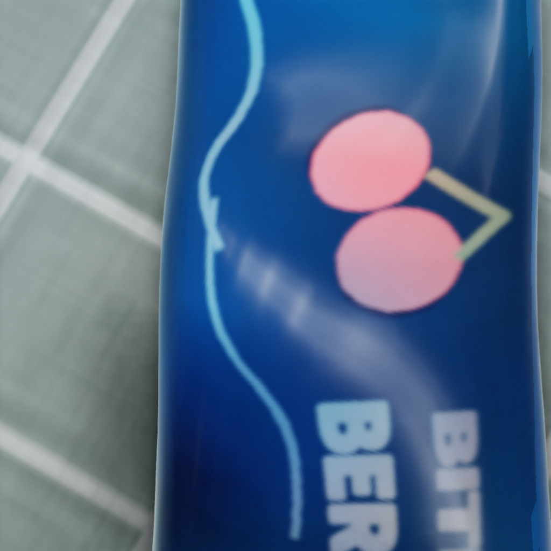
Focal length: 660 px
Q1. I need to know: is point <492, 316> over 0.2 m from the camera? (Y/N)
A1. N

Q2. I'd like to know the distance between point <71, 368> and point <491, 130>. I need it in meters. Reply in plain English.
A2. Roughly 0.071 m in a straight line.

Q3. For point <476, 20> and point <71, 368>, which is farther from the camera? Reply in plain English.
A3. Point <71, 368> is farther.

Q4. how about point <360, 109>, is it farther than 0.04 m from the camera
(Y/N)
A4. Y

Q5. Which one's further back, point <491, 130> or point <112, 58>? Reply in plain English.
A5. Point <112, 58>, I'd say.

Q6. What is the depth value of point <377, 429>? I need it in meters. Reply in plain English.
A6. It's roughly 0.076 m from the lens.

